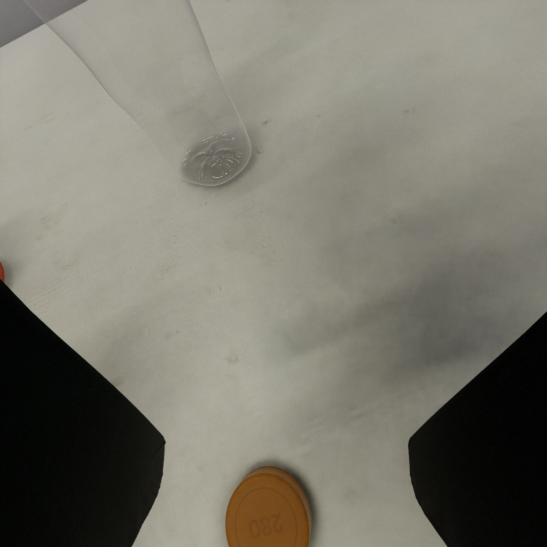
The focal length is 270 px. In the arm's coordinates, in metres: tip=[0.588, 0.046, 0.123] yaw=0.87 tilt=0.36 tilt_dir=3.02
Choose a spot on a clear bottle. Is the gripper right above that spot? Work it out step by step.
Clear bottle: pixel (172, 65)
Going straight down, the gripper lands at: (309, 399)
Error right in the picture ≈ -0.052 m
Error up in the picture ≈ 0.151 m
Picture right, in the arm's axes = (cos(yaw), sin(yaw)) = (cos(0.87), sin(0.87)) = (0.645, 0.764)
Picture up, in the arm's axes = (-sin(yaw), cos(yaw)) = (-0.764, 0.645)
Move = error right × picture right + error up × picture up = -0.052 × (0.645, 0.764) + 0.151 × (-0.764, 0.645) = (-0.149, 0.058) m
Goal = tip + move = (0.588, 0.046) + (-0.149, 0.058) = (0.439, 0.104) m
Distance to move = √((-0.149)² + 0.058²) = 0.160 m
Lined up (within 0.02 m)? 0.160 ≥ 0.02, so no
